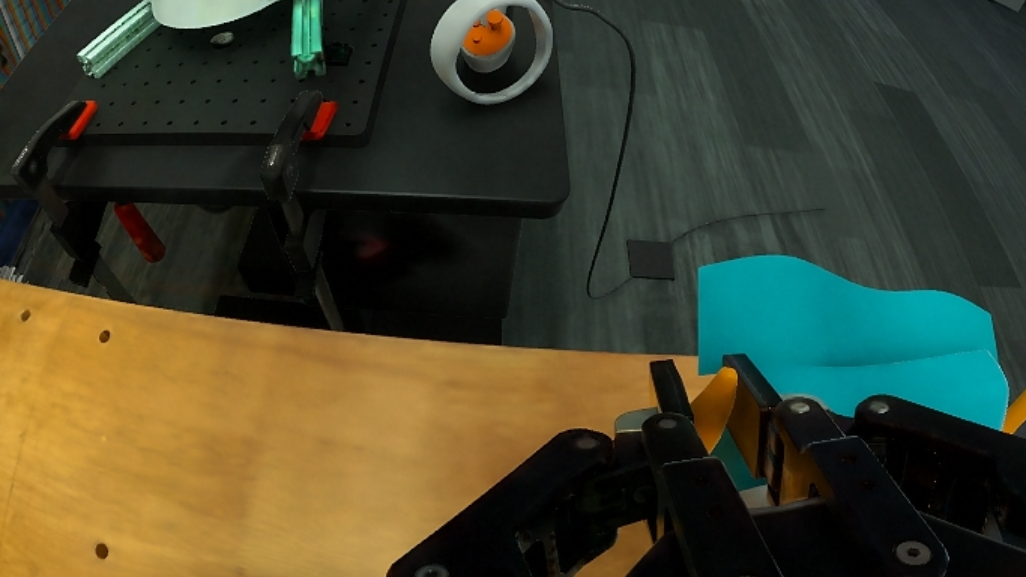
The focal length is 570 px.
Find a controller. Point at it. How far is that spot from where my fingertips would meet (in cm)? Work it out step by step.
Where the fingertips would meet: at (697, 388), depth ~ 16.5 cm
Controller: at (464, 24), depth ~ 37.4 cm
Forward = object depth - fingertip depth = 37.4 - 16.5 = 20.9 cm
Right of the fingertips ~ -11.5 cm
Down from the fingertips ~ -19.5 cm
Total distance = sqrt(forward**2 + right**2 + down**2) = sqrt(20.9**2 + (-11.5)**2 + (-19.5)**2) = 30.8 cm
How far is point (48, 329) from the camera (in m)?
0.25
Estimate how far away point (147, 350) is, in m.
0.27
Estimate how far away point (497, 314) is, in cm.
57.8
